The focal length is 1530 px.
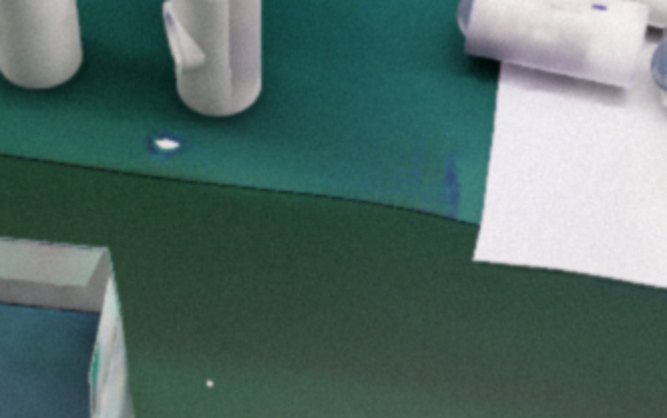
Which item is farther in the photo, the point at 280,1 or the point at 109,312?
the point at 280,1

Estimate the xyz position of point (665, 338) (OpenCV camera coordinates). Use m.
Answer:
(0.168, 0.065, 0.781)

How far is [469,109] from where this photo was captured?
2.833ft

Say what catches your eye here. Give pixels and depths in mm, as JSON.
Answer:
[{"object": "white cylinder", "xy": [527, 19], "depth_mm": 845}]

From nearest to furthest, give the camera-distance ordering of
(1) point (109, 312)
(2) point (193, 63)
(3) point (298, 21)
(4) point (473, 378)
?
1. (1) point (109, 312)
2. (4) point (473, 378)
3. (2) point (193, 63)
4. (3) point (298, 21)

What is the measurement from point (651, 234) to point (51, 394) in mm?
327

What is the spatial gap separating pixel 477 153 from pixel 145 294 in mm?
200

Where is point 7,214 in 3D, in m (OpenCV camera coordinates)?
(-0.174, 0.003, 0.810)

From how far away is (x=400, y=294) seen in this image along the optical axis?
0.790 meters

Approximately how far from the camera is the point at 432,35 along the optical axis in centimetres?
89.6

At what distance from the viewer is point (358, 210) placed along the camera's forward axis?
0.821m

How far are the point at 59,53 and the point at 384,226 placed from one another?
205mm

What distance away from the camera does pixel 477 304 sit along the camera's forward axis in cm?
78.8

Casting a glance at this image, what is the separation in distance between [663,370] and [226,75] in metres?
0.276

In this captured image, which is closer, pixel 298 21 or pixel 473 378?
pixel 473 378

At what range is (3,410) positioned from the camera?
719 millimetres

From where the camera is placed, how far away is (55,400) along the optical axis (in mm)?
706

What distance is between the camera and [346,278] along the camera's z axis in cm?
79.5
